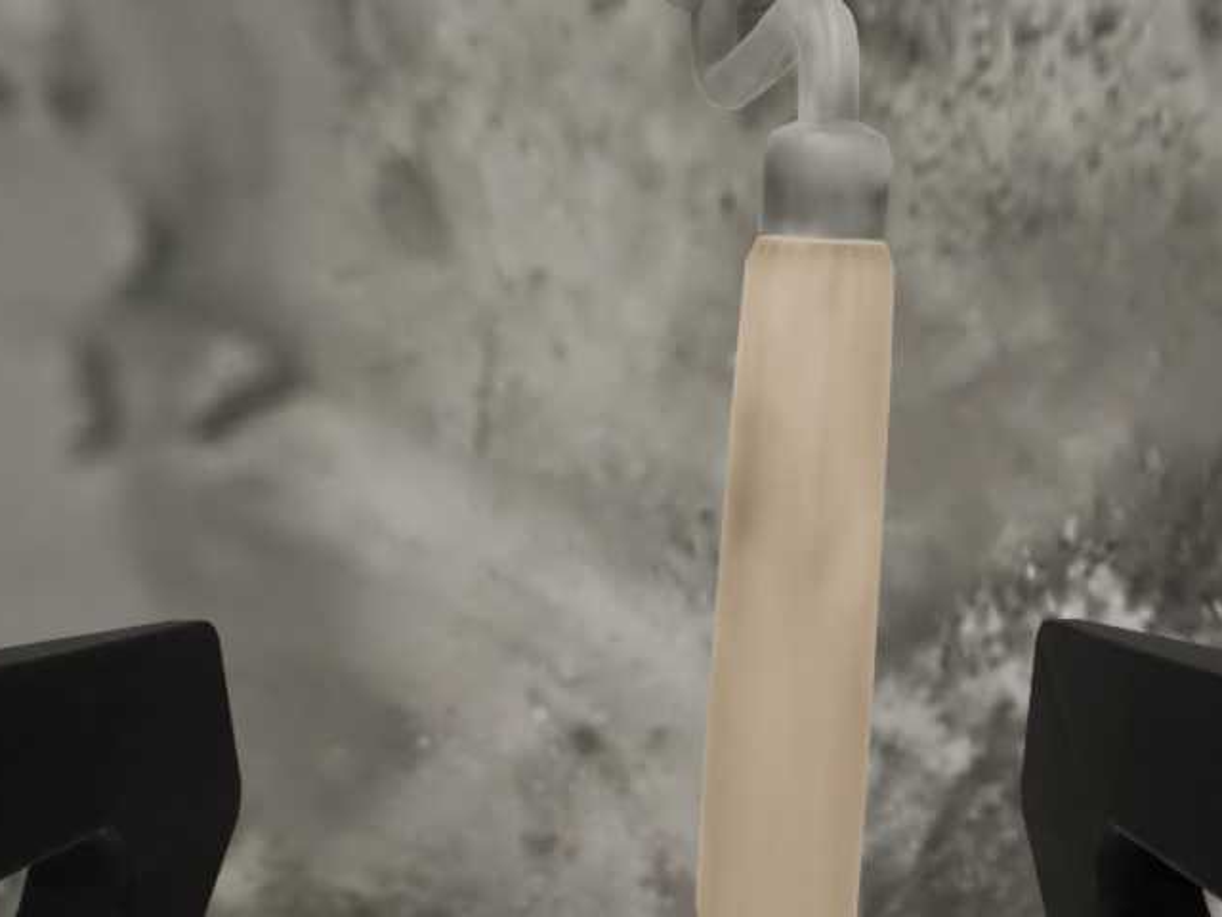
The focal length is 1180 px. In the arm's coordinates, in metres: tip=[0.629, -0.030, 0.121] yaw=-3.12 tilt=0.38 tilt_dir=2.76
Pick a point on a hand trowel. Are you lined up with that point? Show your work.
Hand trowel: at (829, 381)
Going straight down, the gripper lands at: (360, 138)
Error right in the image ≈ 0.063 m
Error up in the image ≈ -0.027 m
Image right, in the arm's axes = (cos(yaw), sin(yaw)) = (cos(-3.12), sin(-3.12)) = (-1.000, -0.022)
Image up, in the arm's axes = (-sin(yaw), cos(yaw)) = (0.022, -1.000)
Move = error right × image right + error up × image up = 0.063 × (-1.000, -0.022) + (-0.027) × (0.022, -1.000) = (-0.064, 0.026) m
Goal = tip + move = (0.629, -0.030) + (-0.064, 0.026) = (0.565, -0.004) m
Length of the move = √((-0.064)² + 0.026²) = 0.069 m
Lined up (within 0.02 m)? 0.069 ≥ 0.02, so no
